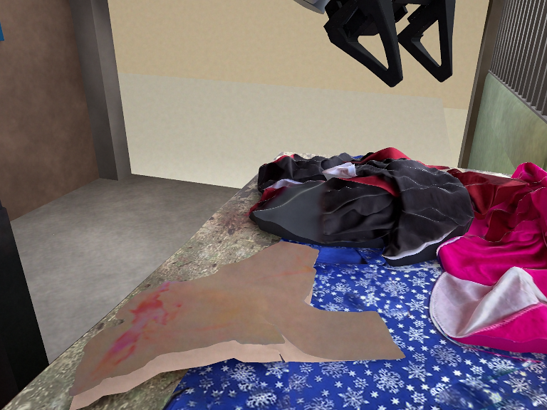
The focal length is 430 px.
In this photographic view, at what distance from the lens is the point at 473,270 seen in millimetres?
507

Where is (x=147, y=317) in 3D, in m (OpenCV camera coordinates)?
(-0.116, 0.105, 0.409)

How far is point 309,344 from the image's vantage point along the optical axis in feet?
1.350

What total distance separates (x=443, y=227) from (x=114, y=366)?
1.360 feet

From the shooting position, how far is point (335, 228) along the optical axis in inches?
23.95

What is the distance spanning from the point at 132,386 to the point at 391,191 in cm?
42.7

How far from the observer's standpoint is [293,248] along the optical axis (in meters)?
0.571

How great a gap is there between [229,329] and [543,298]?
335 mm

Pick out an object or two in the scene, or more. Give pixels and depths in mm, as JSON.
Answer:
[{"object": "flat beige material", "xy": [194, 326], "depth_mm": 396}, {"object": "black garment", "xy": [375, 217], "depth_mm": 602}]

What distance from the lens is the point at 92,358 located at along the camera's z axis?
0.371m

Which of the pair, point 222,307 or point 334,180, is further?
point 334,180

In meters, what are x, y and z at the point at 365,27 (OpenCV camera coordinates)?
(0.082, -0.160, 0.379)

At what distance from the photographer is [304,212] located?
24.82 inches

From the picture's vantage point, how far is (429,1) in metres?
0.408

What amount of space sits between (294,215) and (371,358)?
270 mm

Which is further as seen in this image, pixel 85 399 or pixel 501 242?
pixel 501 242

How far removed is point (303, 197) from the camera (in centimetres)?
65.9

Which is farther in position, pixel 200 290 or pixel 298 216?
pixel 298 216
